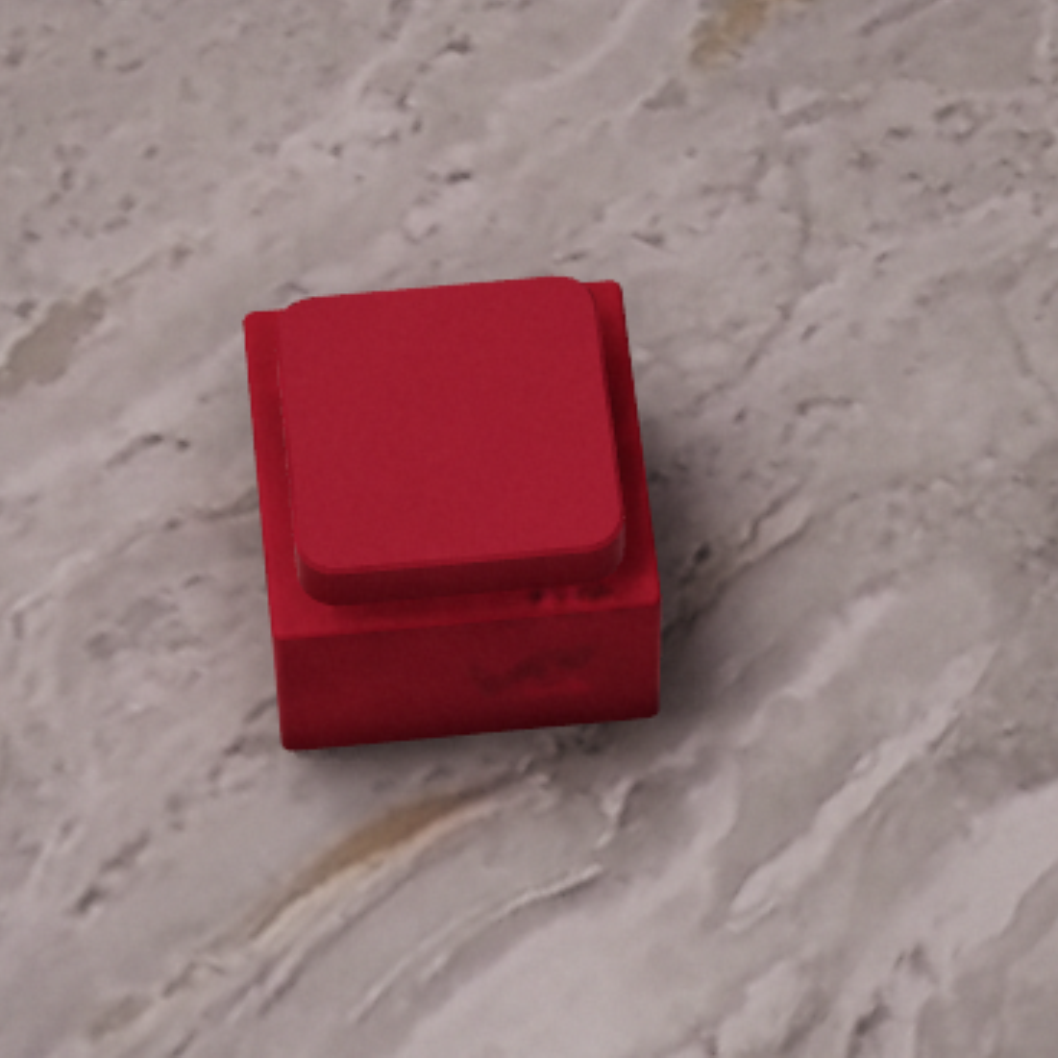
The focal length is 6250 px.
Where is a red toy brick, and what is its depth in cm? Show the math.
Position in the image: (390, 572)
Endpoints: (435, 285), (477, 734)
Span in pixels = √((477 - 435)² + (734 - 285)²) = 451 px
Physical span ≈ 3.8 cm
Distance = focal length · physical span / span in pixels = 6250 · 3.8 / 451 = 52.7 cm
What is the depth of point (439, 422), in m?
0.507
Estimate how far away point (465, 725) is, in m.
0.519
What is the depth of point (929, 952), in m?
0.511
